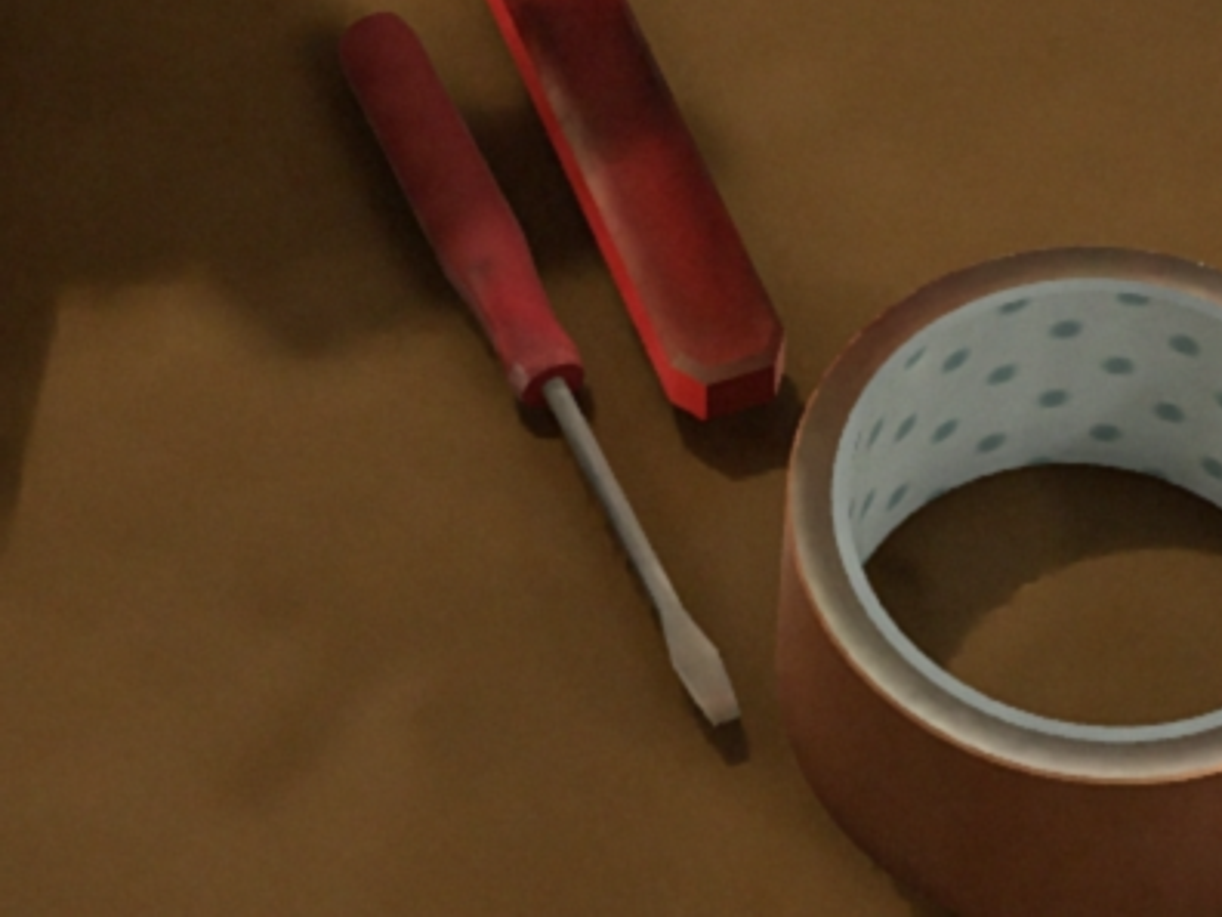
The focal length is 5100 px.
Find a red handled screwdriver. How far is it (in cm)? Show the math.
Pixel: (415, 91)
Opposite edges: (509, 388), (579, 352)
Span in the image = sqrt((579 - 509)^2 + (388 - 352)^2) = 79 px
Physical span: about 1.3 cm
Depth = focal length * physical span / span in the image = 5100 * 1.3 / 79 = 83.9 cm
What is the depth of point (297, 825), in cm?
81.9
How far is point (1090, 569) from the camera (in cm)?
85.8
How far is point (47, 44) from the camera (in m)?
0.910
